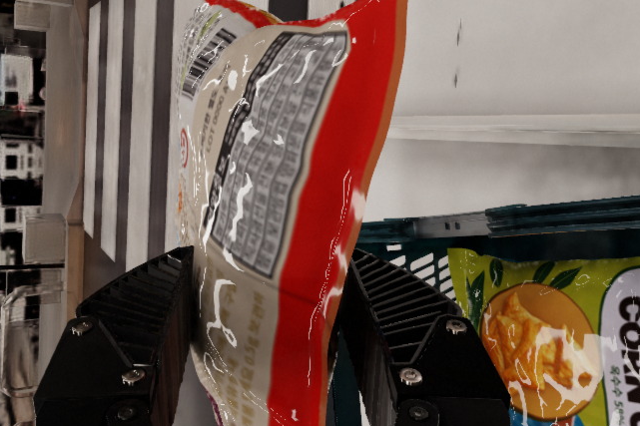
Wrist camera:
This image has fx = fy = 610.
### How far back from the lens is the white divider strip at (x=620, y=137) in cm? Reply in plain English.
That's 38.4cm.

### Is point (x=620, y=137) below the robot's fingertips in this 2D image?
No.

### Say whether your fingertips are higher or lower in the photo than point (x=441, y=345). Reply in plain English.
In the photo, the fingertips appear higher than point (x=441, y=345).

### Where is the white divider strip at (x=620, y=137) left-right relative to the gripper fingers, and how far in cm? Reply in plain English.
22.4cm right, roughly.

